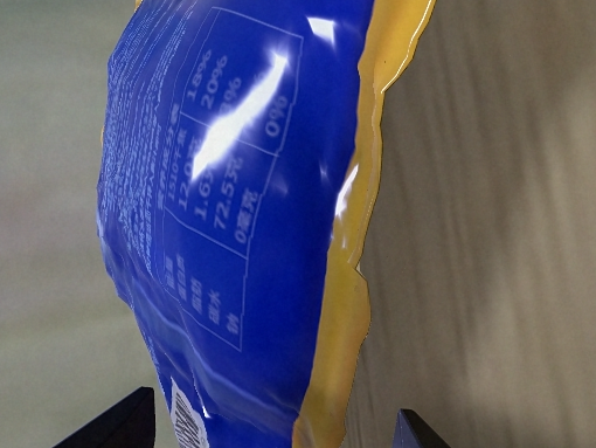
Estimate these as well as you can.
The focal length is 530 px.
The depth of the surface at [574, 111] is 7.7 centimetres.
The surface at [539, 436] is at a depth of 8.9 centimetres.
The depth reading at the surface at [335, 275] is 9.4 centimetres.
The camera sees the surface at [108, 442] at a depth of 8.3 centimetres.
